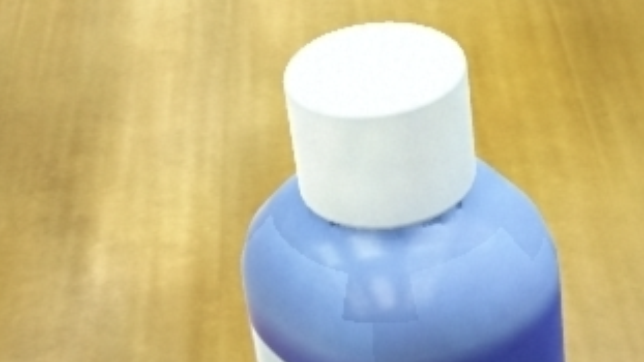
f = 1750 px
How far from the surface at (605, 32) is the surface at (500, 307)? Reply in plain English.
I'd say 34.5cm.
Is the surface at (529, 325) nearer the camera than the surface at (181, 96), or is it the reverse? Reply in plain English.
I'd say the surface at (529, 325).
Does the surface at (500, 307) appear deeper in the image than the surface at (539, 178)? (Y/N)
N
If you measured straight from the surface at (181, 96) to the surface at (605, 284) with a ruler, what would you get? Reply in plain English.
roughly 17.6cm
